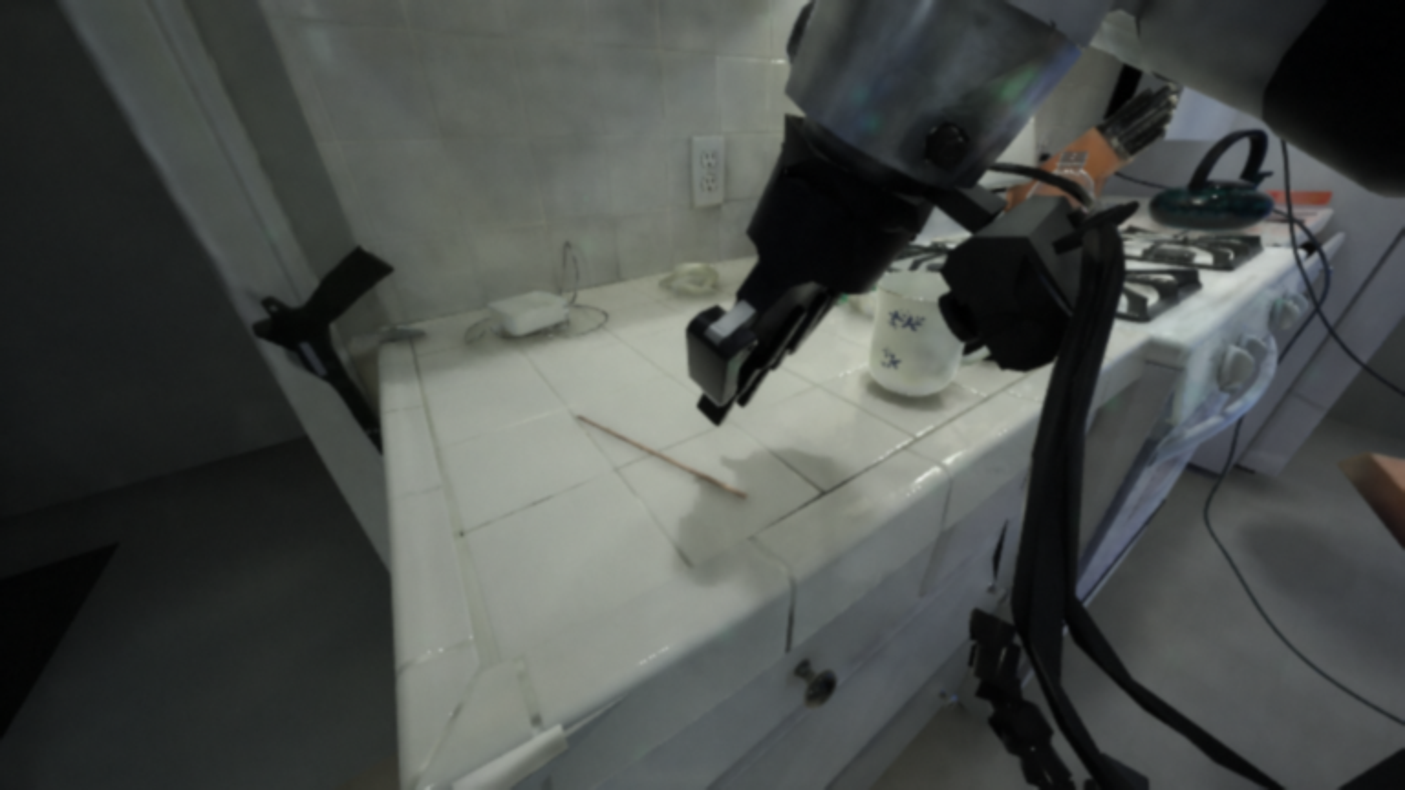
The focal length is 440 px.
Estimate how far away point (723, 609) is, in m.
0.232
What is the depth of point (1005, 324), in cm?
13.0
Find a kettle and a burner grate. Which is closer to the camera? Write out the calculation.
Kettle: at (1204, 209), depth: about 98.0 cm
Burner grate: at (1136, 308), depth: about 57.9 cm
Comparison: 57.9 < 98.0
Answer: burner grate
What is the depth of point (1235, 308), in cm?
60.4
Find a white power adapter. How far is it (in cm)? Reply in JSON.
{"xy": [536, 302], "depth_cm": 56.9}
